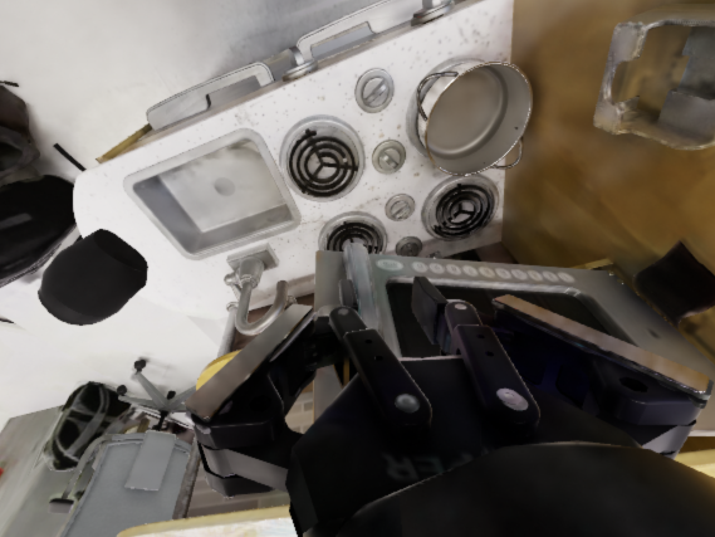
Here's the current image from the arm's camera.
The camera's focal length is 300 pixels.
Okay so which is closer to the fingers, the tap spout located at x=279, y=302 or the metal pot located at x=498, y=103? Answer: tap spout
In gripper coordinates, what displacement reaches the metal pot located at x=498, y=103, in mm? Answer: right by 206 / up by 142 / forward by 300
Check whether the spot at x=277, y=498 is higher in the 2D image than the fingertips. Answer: no
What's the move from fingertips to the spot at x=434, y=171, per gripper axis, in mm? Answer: right by 148 / up by 52 / forward by 356
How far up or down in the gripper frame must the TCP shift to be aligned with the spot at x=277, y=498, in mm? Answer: down by 335
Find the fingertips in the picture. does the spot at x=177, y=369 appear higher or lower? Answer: lower
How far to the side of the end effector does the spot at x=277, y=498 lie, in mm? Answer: left by 98
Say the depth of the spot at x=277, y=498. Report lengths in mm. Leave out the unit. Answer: 382
